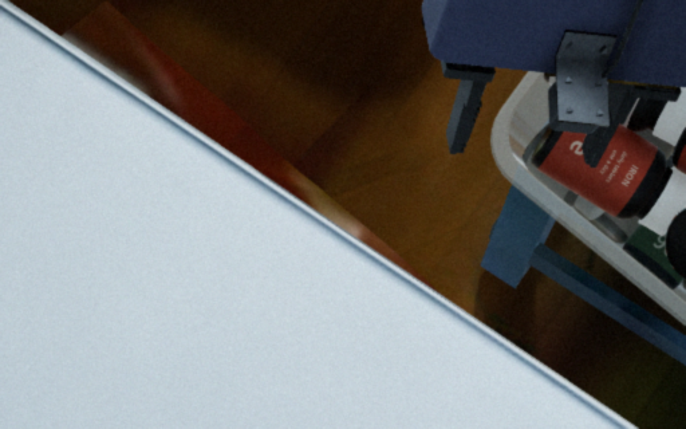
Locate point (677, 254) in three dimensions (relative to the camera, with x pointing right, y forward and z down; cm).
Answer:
(23.3, 170.8, 2.8)

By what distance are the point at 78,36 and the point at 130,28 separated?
4.8cm

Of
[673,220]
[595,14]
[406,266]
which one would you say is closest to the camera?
[595,14]

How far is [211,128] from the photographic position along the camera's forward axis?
2.176 m

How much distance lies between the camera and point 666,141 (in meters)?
1.754

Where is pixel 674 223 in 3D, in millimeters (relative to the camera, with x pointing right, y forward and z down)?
(231, 1708, 6)

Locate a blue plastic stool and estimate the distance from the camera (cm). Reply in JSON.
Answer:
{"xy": [513, 232], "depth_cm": 212.8}

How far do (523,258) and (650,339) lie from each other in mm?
135

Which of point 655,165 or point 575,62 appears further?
point 655,165

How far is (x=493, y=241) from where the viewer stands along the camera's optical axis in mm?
2207

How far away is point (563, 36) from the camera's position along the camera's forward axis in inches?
47.99

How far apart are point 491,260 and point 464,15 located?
3.577 feet

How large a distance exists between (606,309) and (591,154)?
869 millimetres

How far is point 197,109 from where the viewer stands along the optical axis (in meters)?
2.179

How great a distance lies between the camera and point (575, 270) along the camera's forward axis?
2.141 metres

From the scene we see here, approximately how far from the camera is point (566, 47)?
1222mm

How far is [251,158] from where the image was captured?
7.116 feet

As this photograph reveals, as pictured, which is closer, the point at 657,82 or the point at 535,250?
the point at 657,82
